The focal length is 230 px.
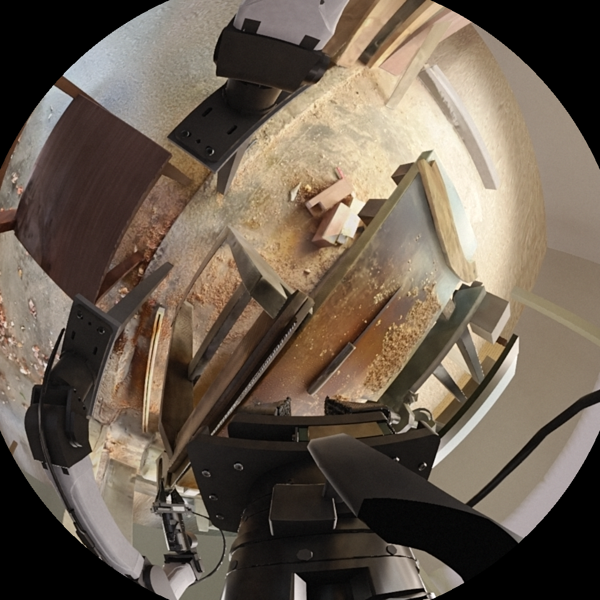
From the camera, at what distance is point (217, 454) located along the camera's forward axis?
67mm

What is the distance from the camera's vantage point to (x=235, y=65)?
0.093 meters

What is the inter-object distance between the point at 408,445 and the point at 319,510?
4.8 cm

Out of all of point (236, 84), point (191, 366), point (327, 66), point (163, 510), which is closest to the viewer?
point (327, 66)

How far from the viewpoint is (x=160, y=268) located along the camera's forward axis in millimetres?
779

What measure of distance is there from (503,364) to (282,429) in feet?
3.115

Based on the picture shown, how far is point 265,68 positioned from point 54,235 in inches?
28.22

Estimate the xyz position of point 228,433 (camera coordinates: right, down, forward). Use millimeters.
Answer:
(-31, 58, 84)

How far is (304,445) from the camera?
0.230 feet

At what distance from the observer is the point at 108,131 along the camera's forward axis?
1.008 feet

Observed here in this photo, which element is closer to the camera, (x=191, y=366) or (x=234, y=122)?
(x=234, y=122)

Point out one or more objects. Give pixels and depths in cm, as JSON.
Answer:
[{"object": "thin light wooden strip", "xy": [149, 377], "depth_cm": 106.8}, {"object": "saw", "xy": [227, 411], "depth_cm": 31.8}, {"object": "file", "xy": [327, 373], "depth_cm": 37.6}, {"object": "curved yellow-tan wooden board", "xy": [456, 256], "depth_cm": 42.0}, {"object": "dark brown wooden furniture", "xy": [110, 180], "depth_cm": 36.8}]

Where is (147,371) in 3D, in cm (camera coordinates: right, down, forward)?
(-85.5, 40.2, 101.9)

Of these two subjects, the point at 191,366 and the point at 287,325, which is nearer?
the point at 287,325

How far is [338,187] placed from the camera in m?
1.039

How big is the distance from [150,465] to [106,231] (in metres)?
1.402

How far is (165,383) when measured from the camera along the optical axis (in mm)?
534

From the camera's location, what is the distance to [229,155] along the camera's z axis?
21.6 cm
